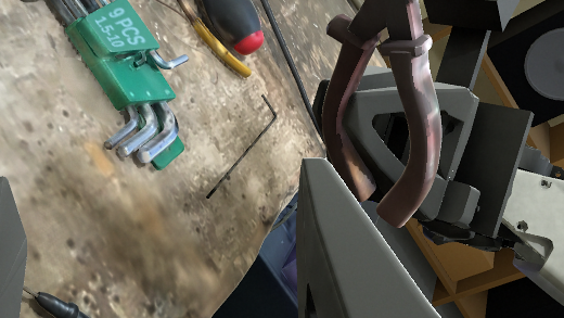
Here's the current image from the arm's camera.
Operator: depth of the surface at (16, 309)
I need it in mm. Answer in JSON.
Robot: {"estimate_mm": 91}
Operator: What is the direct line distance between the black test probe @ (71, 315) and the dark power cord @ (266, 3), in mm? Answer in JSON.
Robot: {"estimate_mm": 352}
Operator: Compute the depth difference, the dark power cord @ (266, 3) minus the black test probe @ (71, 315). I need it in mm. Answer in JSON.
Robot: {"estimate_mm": 278}
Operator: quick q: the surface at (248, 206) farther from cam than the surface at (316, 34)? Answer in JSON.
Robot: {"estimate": false}
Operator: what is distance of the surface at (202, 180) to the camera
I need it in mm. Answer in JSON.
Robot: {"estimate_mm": 462}
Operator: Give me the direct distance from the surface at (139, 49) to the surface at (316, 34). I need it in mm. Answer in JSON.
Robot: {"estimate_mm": 308}
